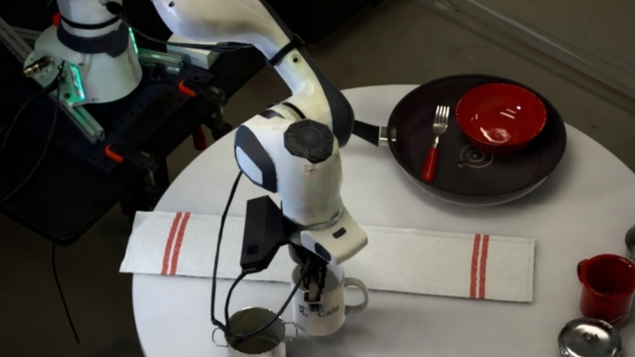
the spot at pixel column 294, row 142 depth estimate	201 cm
camera-to-red mug seen at column 614, row 275 distance	238 cm
farthest of the spot at pixel column 91, row 298 and the spot at pixel column 202, row 248	the spot at pixel column 91, row 298
the red-handled utensil seen at column 440, row 129 distance to camera	268 cm
